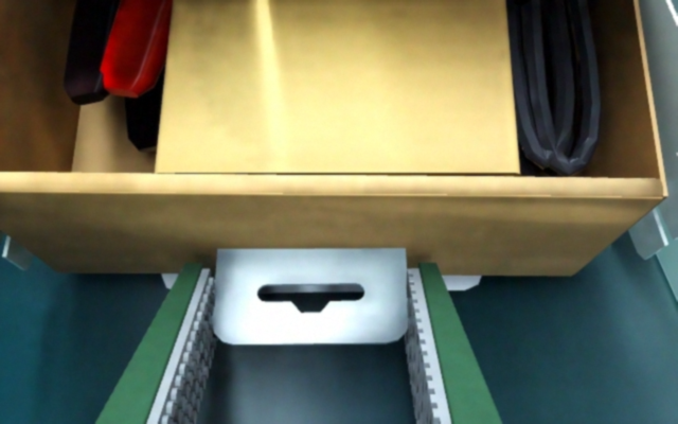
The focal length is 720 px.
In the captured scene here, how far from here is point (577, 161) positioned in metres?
0.189

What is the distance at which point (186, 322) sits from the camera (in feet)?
0.529

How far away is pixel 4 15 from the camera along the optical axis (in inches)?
7.09

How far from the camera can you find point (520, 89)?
0.632 ft

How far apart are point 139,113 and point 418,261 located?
3.63 inches

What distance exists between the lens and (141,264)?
8.15 inches

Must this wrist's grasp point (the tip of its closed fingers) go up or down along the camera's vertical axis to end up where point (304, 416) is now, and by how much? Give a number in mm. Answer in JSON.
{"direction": "down", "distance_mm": 35}

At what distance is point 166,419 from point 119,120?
12.4 cm

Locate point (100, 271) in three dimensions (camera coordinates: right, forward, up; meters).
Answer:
(-0.071, 0.215, -0.018)

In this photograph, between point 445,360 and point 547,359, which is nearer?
point 445,360

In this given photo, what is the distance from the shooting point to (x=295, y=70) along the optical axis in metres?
0.171

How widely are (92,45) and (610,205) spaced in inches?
5.31

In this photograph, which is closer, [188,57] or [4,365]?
[188,57]

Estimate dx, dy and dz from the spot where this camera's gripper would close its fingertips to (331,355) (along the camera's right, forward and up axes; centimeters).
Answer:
(0.5, 2.8, -1.9)

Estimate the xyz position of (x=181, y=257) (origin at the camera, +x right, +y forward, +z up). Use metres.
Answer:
(-0.043, 0.200, -0.012)

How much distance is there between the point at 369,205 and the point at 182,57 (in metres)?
0.057

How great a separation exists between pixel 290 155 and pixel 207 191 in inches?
0.83

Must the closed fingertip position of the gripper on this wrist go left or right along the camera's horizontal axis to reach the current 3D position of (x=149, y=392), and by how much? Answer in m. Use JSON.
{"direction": "left", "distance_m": 0.029}

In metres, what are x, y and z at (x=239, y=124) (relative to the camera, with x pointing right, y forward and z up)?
(-0.023, 0.166, 0.020)

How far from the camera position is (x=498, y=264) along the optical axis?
0.675ft

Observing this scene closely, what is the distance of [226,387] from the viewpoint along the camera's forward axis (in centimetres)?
21.2

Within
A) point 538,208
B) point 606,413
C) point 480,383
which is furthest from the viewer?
point 606,413

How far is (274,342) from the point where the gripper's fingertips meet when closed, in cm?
1.6

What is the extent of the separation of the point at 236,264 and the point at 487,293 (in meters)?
0.085

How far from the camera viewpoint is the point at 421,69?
17.2 cm

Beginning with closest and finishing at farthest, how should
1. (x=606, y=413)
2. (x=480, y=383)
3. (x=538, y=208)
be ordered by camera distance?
(x=480, y=383) < (x=538, y=208) < (x=606, y=413)

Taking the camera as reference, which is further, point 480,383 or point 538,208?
point 538,208
